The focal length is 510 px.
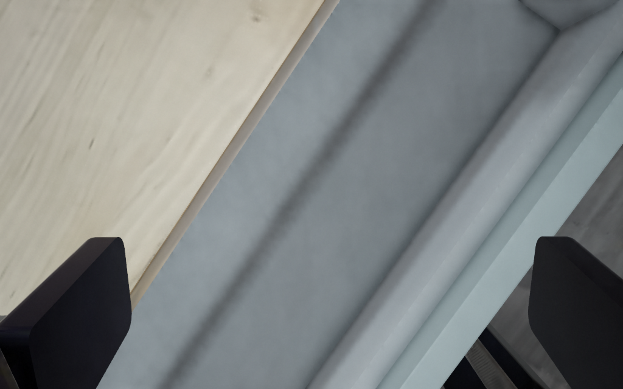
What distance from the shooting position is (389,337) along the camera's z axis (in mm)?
290

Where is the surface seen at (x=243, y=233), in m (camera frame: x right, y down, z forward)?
(-0.050, 0.029, 0.382)

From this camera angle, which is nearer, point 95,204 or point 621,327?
point 621,327

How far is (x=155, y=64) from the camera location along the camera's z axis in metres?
0.216

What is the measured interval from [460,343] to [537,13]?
0.241 m

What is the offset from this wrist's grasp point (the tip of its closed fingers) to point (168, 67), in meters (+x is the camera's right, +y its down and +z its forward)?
(-0.064, -0.069, 0.094)

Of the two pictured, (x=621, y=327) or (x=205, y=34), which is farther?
(x=205, y=34)

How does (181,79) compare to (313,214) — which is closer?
(181,79)

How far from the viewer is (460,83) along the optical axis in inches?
14.45

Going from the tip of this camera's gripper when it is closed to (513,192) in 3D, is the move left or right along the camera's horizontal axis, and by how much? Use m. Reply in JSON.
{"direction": "right", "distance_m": 0.107}

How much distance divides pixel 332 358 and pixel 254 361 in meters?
0.062

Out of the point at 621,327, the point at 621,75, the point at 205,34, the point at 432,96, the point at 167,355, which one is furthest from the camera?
the point at 167,355

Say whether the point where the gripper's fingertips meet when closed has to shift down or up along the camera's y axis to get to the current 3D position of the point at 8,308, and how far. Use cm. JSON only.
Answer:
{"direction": "down", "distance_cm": 3.5}

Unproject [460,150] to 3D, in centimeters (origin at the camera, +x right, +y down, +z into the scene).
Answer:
(10.8, -3.2, 37.1)

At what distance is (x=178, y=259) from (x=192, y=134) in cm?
19.0

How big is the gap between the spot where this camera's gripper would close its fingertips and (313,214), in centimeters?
25.7

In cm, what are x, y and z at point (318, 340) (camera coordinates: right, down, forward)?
(0.5, 11.0, 38.7)

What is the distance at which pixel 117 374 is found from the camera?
39.5 centimetres

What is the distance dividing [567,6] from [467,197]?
140 mm

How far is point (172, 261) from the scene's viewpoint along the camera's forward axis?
1.264 feet

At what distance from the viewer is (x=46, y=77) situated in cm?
21.7

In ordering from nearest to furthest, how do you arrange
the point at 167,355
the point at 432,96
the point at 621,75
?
the point at 621,75, the point at 432,96, the point at 167,355

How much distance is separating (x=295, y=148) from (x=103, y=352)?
287 millimetres

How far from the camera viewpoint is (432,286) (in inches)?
11.29

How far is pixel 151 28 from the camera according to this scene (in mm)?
214

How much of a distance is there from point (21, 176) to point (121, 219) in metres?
0.047

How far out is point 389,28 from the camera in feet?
1.198
